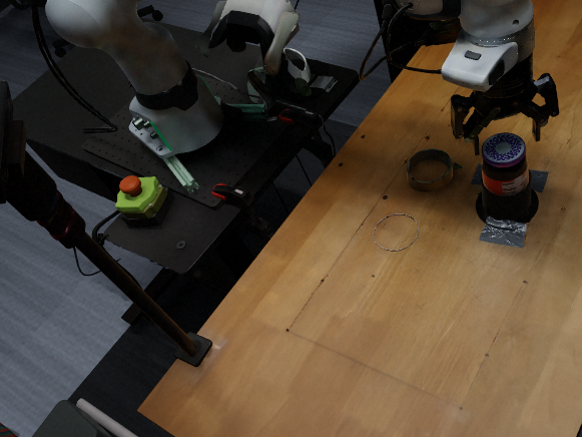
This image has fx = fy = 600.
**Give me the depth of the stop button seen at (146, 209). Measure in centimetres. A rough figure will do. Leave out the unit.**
121

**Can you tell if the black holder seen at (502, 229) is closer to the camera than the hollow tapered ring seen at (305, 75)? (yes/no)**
yes

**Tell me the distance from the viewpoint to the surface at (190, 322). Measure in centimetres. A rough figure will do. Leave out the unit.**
216

